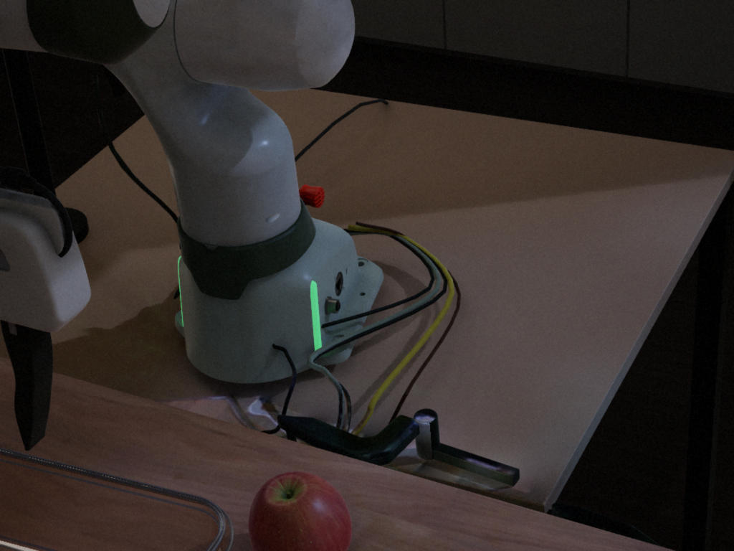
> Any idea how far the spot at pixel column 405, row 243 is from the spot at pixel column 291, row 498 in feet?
2.0
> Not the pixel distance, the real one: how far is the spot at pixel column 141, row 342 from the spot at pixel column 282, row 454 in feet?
1.4
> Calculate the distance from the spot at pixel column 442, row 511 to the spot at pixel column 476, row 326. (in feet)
1.4
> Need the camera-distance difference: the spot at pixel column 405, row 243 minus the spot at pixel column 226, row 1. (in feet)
1.2
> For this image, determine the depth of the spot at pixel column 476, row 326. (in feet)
4.9
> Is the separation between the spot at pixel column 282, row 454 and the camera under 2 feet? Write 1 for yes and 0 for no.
0
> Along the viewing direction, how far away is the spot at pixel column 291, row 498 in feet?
3.3
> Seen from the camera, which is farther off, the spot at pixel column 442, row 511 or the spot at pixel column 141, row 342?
spot at pixel column 141, row 342
